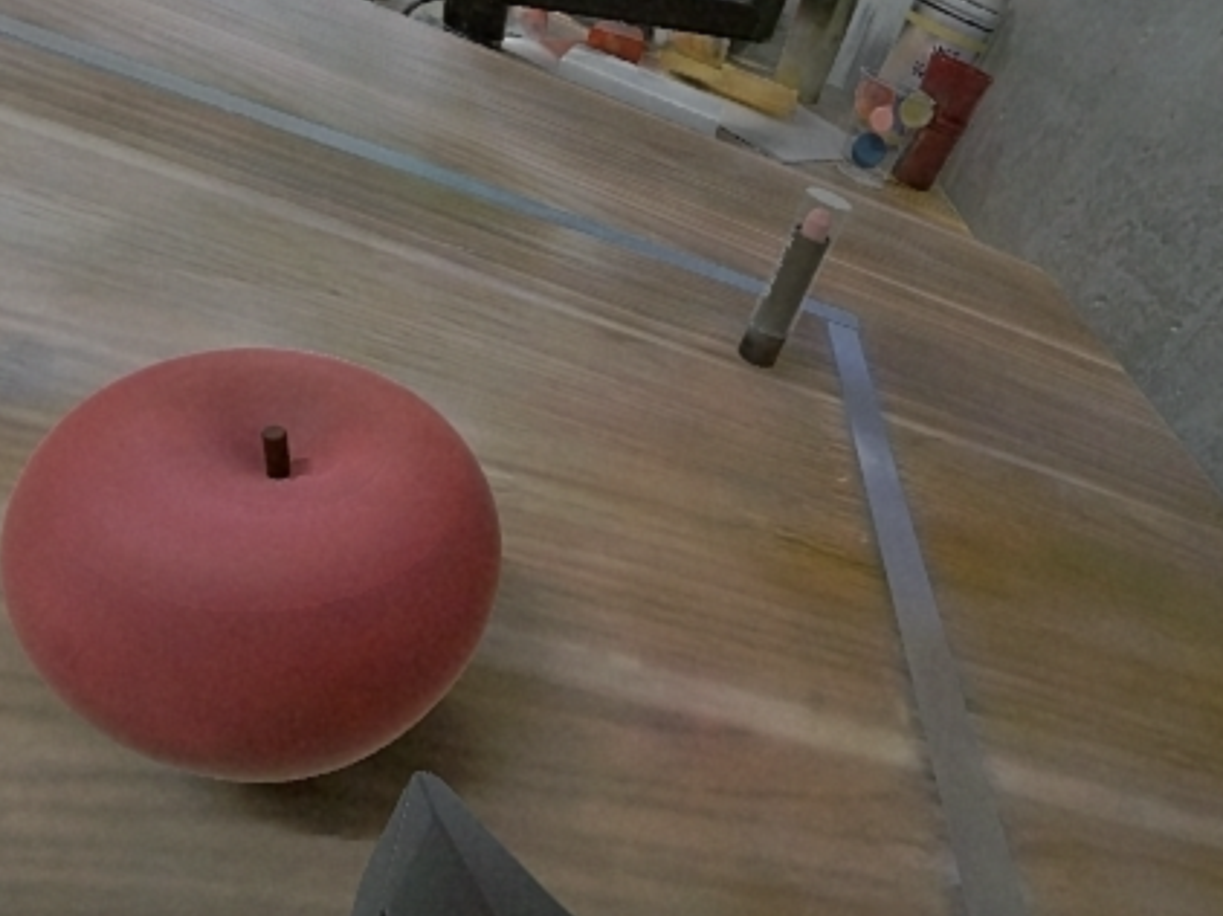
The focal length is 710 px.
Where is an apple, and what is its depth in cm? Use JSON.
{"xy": [265, 586], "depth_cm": 9.7}
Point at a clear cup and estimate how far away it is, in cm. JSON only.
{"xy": [888, 131], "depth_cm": 75.5}
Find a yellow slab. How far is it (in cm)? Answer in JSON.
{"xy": [783, 102], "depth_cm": 91.1}
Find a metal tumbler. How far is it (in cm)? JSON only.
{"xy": [824, 21], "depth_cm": 95.8}
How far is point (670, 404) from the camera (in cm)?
27.8
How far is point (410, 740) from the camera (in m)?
0.153
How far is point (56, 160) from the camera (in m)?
0.260
